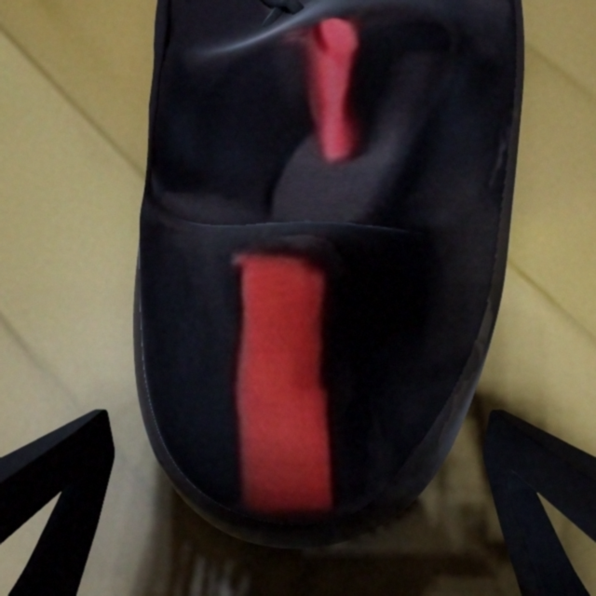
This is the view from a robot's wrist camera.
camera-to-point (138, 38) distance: 7.4 inches
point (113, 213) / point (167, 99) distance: 1.8 inches
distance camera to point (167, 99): 5.7 inches
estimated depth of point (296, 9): 5.9 inches
